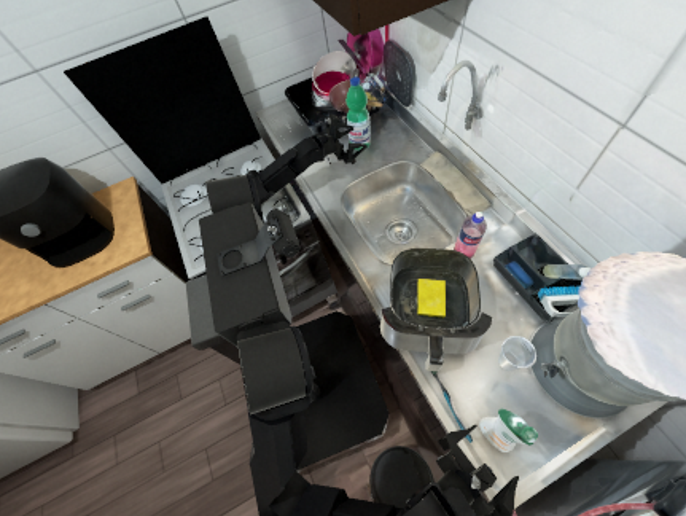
Prompt: Between the black air fryer basket at 427,263 and the spot at pixel 177,410, how far is it?
Response: 164.5 centimetres

Prompt: what's the real distance the pink dish soap bottle at 467,242 to the spot at pixel 397,395
Response: 111.2 centimetres

Prompt: Compute the norm of the vector from the green bleach bottle at 357,93 to the white scalloped cover at 674,328.
Response: 106.1 centimetres

Prompt: Along the viewing direction, how far away is the spot at pixel 13,201?
Response: 108.0 centimetres

Prompt: At what distance from the camera does the green bleach bottle at 357,93 appear?
Response: 116.8 centimetres

